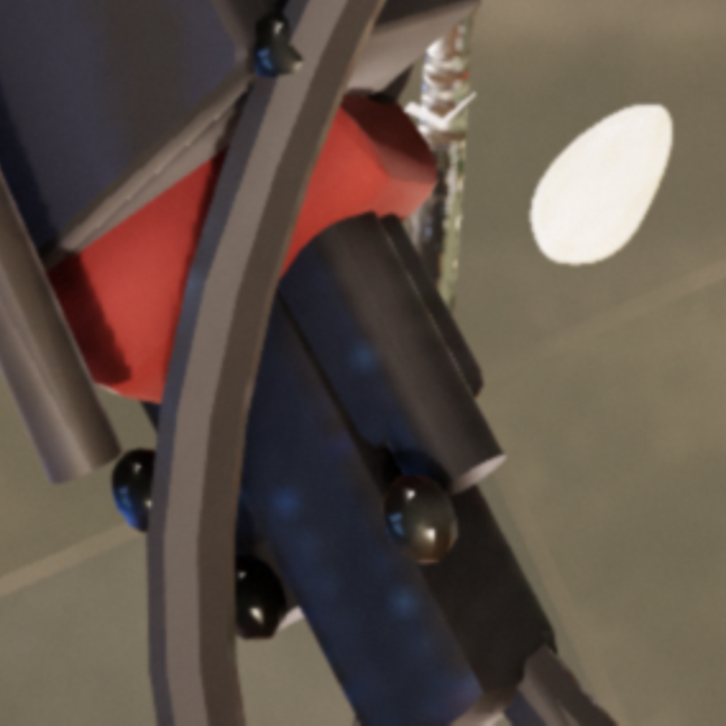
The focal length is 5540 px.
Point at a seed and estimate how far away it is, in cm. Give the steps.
Pixel: (630, 149)
Edge pixels: (552, 258), (654, 105)
Apparent size = sqrt((654 - 552)^2 + (258 - 105)^2) = 184 px
Actual size: about 2.0 cm
Distance from the camera = focal length * actual size / apparent size = 5540 * 2.0 / 184 = 60.2 cm
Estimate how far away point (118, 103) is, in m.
0.301
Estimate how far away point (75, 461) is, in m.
0.299
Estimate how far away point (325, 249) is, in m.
0.308
